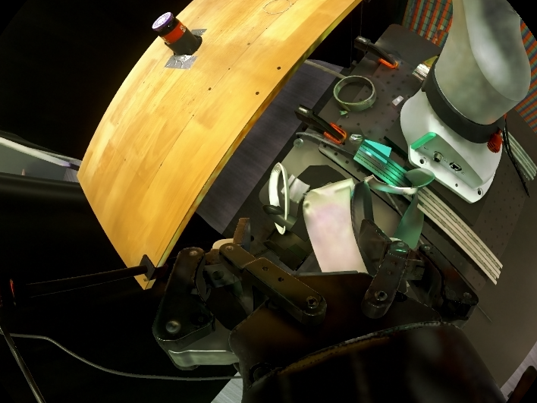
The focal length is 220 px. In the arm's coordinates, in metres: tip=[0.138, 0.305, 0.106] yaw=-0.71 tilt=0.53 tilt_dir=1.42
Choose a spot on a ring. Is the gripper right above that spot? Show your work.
Ring: at (353, 107)
Where the gripper would land: (309, 223)
Gap right in the image ≈ 0.074 m
Gap up in the image ≈ 0.213 m
Image right, in the arm's axes = (cos(yaw), sin(yaw)) = (cos(-0.71), sin(-0.71)) = (0.758, -0.652)
Image up, in the arm's axes = (-sin(yaw), cos(yaw)) = (0.652, 0.758)
Move = gap right · image right + gap up · image up = 0.074 · (0.758, -0.652) + 0.213 · (0.652, 0.758) = (0.195, 0.113) m
Goal = tip + move = (0.138, 0.305) + (0.195, 0.113) = (0.333, 0.418) m
Length of the move = √(0.195² + 0.113²) = 0.225 m
Lined up (within 0.02 m)? 0.225 ≥ 0.02, so no
